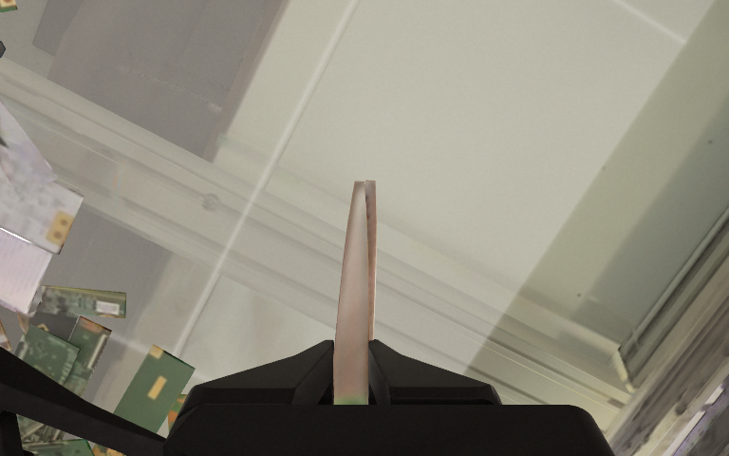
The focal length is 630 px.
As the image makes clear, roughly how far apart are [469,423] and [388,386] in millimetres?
16

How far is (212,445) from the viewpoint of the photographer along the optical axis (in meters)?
0.097

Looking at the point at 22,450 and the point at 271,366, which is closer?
the point at 271,366

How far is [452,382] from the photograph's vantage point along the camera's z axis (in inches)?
4.48

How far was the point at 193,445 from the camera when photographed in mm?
97

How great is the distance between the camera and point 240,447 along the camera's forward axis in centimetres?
9.8

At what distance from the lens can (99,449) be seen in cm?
48.0

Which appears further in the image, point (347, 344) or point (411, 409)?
point (347, 344)

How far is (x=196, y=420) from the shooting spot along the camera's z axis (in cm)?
10.1

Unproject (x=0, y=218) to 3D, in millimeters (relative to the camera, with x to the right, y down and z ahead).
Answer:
(-246, -6, 423)

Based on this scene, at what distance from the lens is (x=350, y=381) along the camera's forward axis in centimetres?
18.1

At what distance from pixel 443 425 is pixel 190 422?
0.041 metres

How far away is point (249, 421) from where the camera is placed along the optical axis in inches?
4.00

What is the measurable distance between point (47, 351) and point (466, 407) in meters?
0.431

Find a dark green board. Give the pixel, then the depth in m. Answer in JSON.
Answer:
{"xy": [161, 393], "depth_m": 0.462}

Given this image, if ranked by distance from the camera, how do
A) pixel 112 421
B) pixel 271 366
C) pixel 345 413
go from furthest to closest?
pixel 112 421 → pixel 271 366 → pixel 345 413

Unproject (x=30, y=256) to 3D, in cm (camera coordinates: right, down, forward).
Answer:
(-23.1, 1.9, 43.3)
